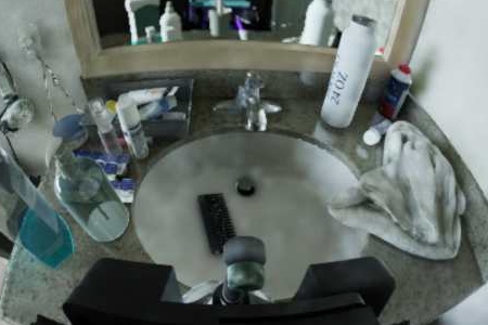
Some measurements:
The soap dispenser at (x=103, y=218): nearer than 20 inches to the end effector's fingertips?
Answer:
yes
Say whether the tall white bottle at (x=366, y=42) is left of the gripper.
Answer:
no
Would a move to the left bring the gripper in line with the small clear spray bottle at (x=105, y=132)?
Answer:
yes
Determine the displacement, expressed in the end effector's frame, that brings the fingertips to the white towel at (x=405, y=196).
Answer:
right: 13.0 inches, then down: 1.9 inches, then forward: 8.3 inches
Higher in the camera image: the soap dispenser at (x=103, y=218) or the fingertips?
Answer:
the soap dispenser at (x=103, y=218)
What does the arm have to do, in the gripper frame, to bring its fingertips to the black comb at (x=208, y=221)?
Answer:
left: 1.5 inches, then down: 5.5 inches, then forward: 12.6 inches
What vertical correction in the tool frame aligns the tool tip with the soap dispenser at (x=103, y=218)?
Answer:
down: 1.0 inches
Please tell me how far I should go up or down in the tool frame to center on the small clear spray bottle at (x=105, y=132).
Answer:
up: 2.3 inches
